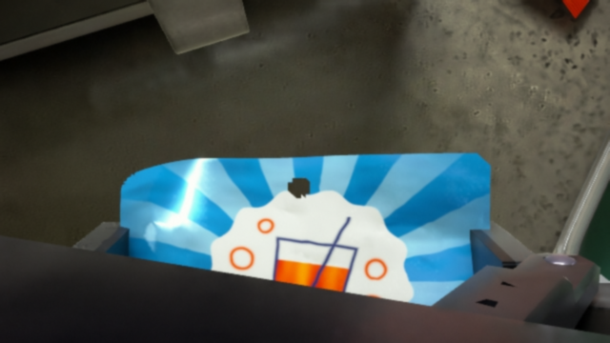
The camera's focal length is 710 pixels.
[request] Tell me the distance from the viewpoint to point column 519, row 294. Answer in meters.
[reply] about 0.084 meters
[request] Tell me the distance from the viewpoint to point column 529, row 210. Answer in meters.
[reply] about 0.334 meters
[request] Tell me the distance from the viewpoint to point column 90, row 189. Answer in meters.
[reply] about 0.342 meters
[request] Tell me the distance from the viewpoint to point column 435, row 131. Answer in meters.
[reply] about 0.344 meters
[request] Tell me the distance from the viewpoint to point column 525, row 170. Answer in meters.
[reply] about 0.338 meters
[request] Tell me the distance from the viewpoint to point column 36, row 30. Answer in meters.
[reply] about 0.304 meters
